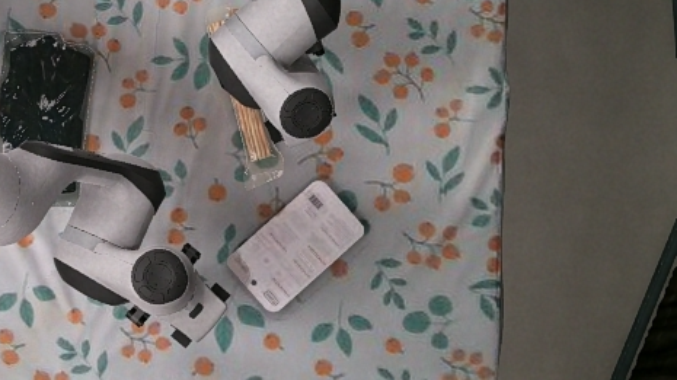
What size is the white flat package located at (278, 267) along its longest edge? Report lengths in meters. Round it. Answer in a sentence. Physically, the white flat package located at (278, 267) is about 0.2 meters in length.
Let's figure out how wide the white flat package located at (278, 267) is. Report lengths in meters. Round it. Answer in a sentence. A grasp on the white flat package located at (278, 267) requires a jaw opening of about 0.1 meters.
